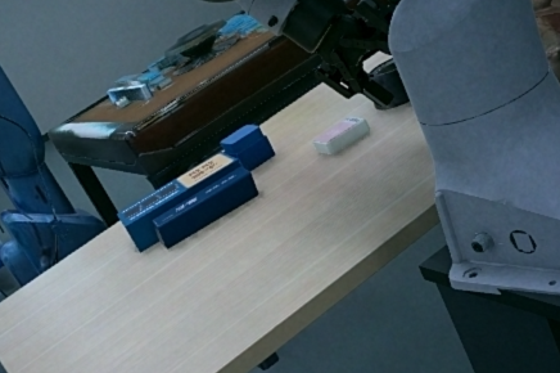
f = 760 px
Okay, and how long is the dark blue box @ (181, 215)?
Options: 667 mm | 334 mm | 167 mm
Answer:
167 mm
